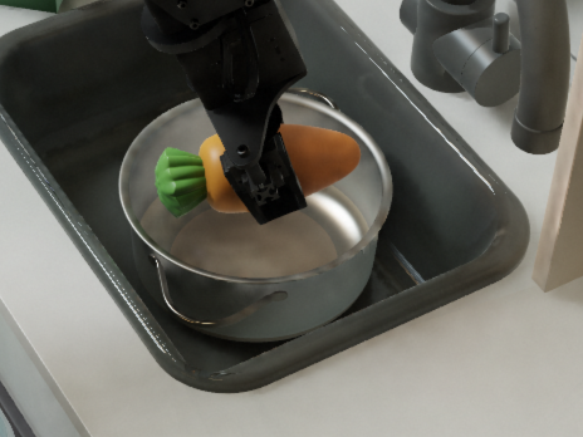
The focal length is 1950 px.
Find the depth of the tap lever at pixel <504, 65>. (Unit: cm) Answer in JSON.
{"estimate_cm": 86.9}
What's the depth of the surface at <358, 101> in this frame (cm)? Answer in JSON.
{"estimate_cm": 92.6}
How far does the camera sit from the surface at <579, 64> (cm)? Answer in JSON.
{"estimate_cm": 73.6}
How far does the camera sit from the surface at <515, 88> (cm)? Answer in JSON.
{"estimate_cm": 88.5}
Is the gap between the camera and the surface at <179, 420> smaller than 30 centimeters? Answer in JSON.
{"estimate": false}
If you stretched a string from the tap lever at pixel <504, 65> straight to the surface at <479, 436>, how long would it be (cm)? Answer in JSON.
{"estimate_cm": 18.5}
